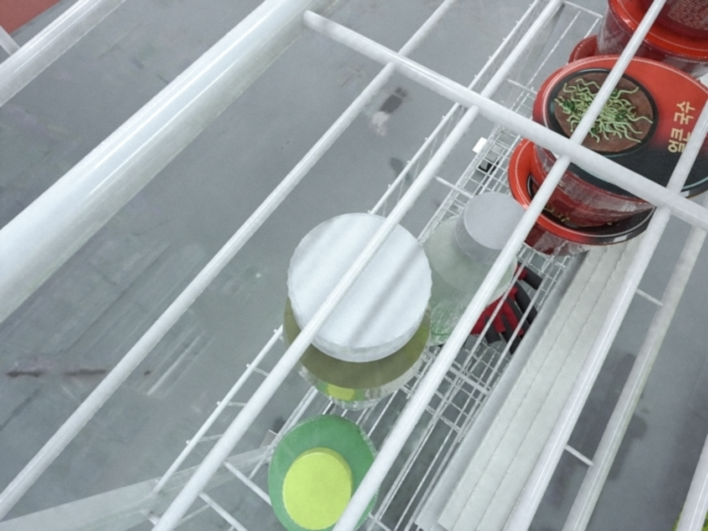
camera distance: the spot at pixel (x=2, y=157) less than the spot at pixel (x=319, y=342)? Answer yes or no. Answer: No.
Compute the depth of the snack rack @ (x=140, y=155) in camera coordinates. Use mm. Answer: 87
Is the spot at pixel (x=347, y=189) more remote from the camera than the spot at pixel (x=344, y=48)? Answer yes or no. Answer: No.
